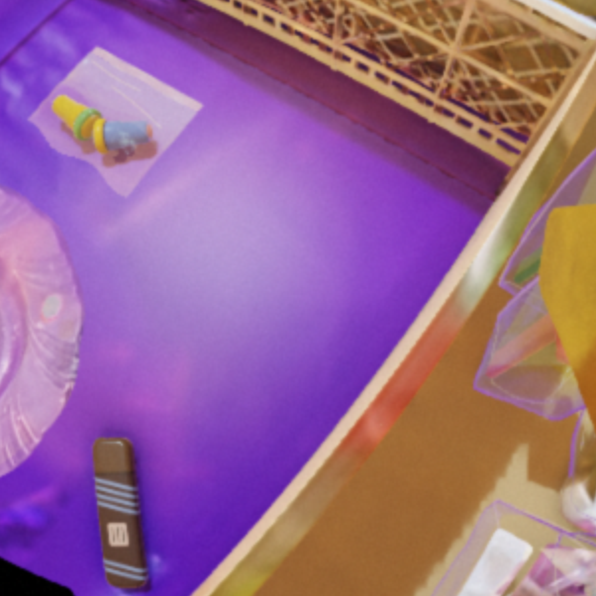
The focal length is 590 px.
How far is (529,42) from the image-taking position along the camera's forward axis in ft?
0.902

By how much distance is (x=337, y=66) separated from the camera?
0.368 m

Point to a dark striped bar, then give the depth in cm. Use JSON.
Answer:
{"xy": [131, 573], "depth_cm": 27.9}

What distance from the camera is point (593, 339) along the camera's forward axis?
3.09 inches

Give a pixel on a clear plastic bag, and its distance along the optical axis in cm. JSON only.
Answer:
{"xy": [119, 115], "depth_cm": 34.0}

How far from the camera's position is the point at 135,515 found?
0.289 metres

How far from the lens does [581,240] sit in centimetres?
8.1

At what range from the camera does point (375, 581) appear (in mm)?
285

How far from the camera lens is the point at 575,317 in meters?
0.084

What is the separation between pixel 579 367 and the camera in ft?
0.273
